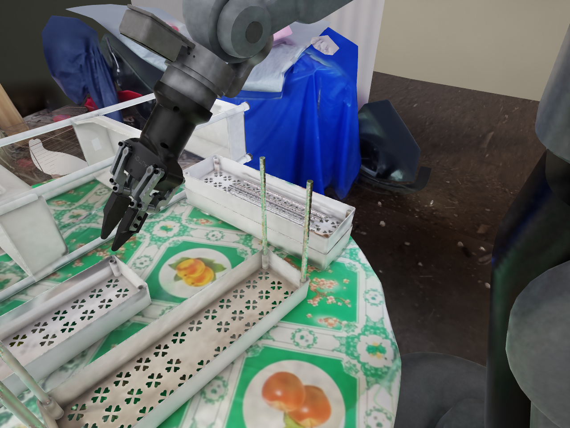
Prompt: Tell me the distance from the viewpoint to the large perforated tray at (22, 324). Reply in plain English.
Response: 46.6 cm.

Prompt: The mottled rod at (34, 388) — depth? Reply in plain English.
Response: About 33.9 cm.

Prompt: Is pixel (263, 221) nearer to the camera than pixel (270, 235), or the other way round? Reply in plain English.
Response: Should be pixel (263, 221).

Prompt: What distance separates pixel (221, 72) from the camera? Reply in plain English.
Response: Estimated at 36.7 cm.

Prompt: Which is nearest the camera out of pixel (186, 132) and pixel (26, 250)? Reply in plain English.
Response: Pixel (186, 132), I think.

